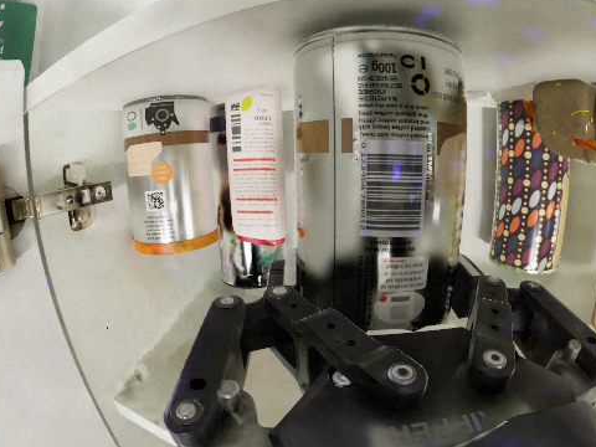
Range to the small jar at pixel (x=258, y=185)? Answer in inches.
Around 9.1 inches.
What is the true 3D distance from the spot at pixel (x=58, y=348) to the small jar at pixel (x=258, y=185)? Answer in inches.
Around 7.8 inches.
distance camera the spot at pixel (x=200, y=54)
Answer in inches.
Around 4.9 inches.
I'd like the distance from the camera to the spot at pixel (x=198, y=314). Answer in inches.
Around 13.5 inches.
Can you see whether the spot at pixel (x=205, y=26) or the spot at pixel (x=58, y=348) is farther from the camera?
The spot at pixel (x=58, y=348).
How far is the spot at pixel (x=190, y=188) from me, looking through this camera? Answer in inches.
Around 8.8 inches.
